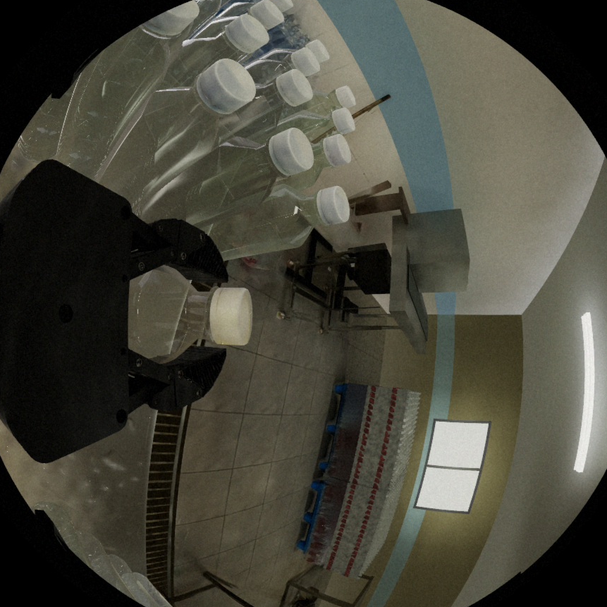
camera to the point at (x=211, y=96) distance pls
Use m. Leave out the unit.
0.085
camera to the bottle near (x=163, y=125) distance pls
Use m. Leave out the unit.
0.096
camera to the point at (x=248, y=321) distance pls
Use m. Leave out the unit.
0.130
